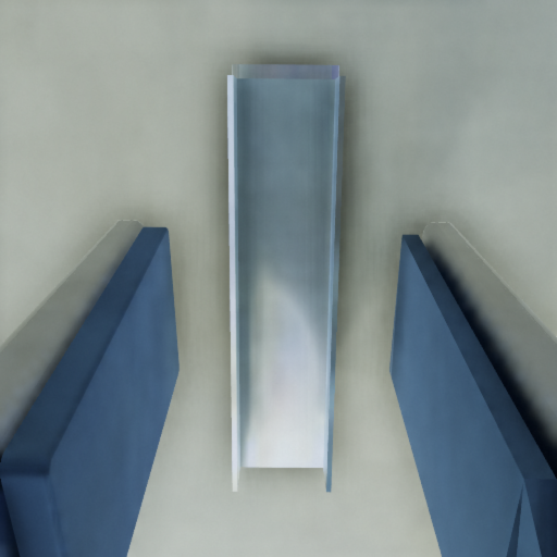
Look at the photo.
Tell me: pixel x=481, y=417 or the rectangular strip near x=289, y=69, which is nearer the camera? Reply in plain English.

Pixel x=481, y=417.

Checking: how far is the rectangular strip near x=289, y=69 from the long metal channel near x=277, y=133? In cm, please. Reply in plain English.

roughly 0.7 cm

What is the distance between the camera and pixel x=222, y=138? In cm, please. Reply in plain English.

The depth is 8.5 cm.

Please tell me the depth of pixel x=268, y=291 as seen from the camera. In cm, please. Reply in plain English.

Roughly 7.6 cm from the viewpoint.

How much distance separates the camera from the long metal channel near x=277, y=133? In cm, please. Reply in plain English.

Looks like 7.1 cm.

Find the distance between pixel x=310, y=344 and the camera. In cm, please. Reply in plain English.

Its depth is about 7.8 cm.

